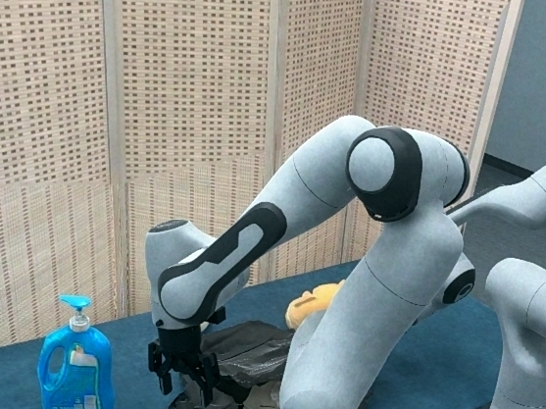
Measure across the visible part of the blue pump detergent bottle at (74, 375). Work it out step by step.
Real size ≈ 13.3 cm
Edge pixels: (39, 378), (110, 373)
Size in pixels = sqrt((110 - 39)^2 + (378 - 373)^2) = 71 px
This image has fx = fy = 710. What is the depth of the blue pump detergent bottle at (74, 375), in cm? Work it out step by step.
Distance from the camera = focal length * real size / size in pixels = 710 * 13.3 / 71 = 133.0 cm
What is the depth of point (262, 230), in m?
1.02
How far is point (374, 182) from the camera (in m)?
0.88
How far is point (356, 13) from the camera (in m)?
2.17
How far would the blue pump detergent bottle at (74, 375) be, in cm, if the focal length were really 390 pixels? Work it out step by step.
Distance from the camera = focal length * real size / size in pixels = 390 * 13.3 / 71 = 73.1 cm
